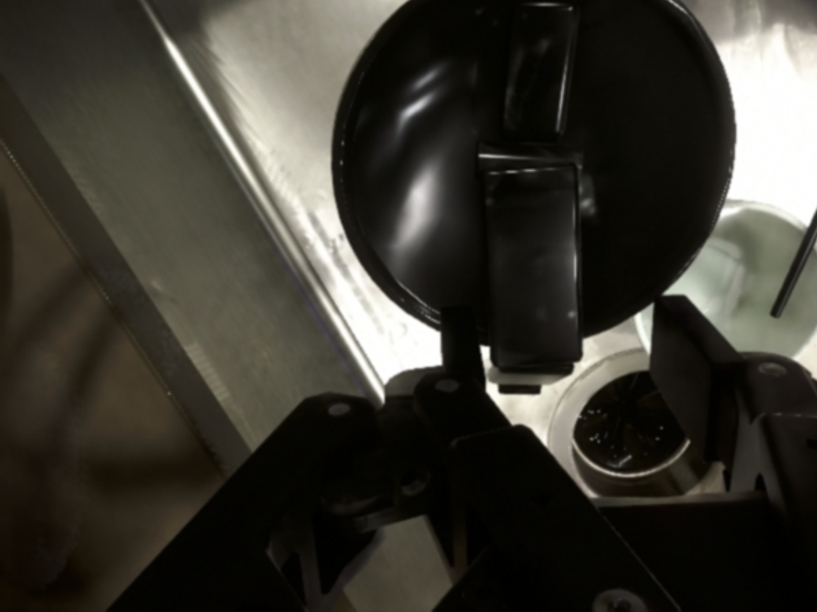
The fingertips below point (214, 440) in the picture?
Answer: No.
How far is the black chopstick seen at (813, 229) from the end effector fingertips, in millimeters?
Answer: Approximately 193 mm.
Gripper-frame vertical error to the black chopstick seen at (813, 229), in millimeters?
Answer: Down: 13 mm.
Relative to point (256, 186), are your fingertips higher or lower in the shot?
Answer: Lower.
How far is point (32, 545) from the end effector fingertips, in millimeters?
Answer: Approximately 167 mm.
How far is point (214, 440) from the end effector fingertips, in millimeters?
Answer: Approximately 106 mm.
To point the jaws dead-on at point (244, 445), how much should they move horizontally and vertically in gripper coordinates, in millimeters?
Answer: Left: 89 mm and down: 54 mm.
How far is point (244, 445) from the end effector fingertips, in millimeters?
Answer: Approximately 110 mm.
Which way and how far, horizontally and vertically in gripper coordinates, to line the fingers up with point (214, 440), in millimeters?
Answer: Left: 94 mm and down: 43 mm.
